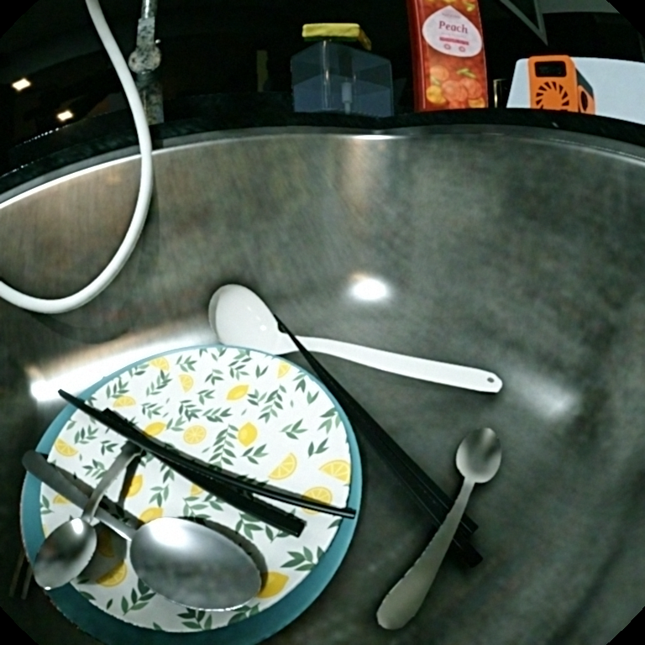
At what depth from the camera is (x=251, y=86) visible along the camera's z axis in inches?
12.62

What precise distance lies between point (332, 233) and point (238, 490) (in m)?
0.275

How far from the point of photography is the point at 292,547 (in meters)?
0.102

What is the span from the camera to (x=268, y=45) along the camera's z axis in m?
0.296

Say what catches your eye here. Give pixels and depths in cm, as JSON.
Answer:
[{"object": "clear soap dispenser", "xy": [343, 88], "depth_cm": 28.3}, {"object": "black chopstick", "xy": [408, 486], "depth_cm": 14.1}, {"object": "teaspoon", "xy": [403, 607], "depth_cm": 8.2}, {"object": "black utensil", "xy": [227, 493], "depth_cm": 12.2}, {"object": "yellow sponge", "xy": [327, 29], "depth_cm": 24.5}, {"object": "large metal utensil", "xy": [215, 574], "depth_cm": 8.9}]

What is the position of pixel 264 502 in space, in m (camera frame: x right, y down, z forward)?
(-0.029, 0.090, 0.127)

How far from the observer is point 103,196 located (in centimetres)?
19.7

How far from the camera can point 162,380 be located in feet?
0.669

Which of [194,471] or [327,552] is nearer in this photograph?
[327,552]

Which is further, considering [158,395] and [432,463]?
[158,395]

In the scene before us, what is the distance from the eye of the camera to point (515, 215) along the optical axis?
0.194 m

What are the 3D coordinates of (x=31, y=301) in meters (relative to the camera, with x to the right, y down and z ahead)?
(-0.245, -0.017, 0.163)

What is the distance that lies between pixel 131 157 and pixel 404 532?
1.140 feet

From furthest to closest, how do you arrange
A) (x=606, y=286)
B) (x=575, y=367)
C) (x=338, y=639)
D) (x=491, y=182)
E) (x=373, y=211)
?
(x=373, y=211), (x=491, y=182), (x=575, y=367), (x=606, y=286), (x=338, y=639)

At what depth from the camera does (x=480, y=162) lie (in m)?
0.206

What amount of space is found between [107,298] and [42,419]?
0.479 feet

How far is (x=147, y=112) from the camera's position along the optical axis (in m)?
0.223

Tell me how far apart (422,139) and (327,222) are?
14.0 centimetres
